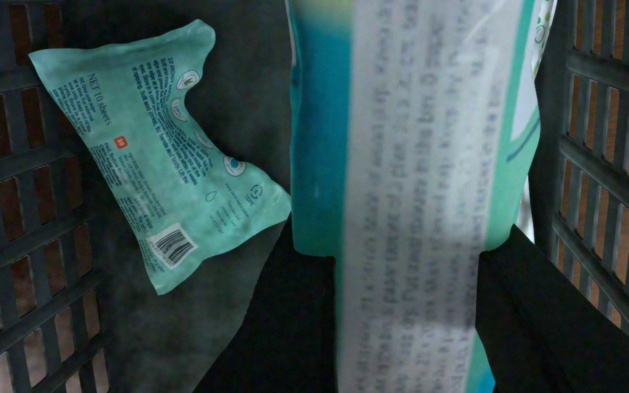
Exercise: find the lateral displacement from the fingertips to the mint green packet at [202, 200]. Left: 61 mm
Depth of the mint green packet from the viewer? 305 mm
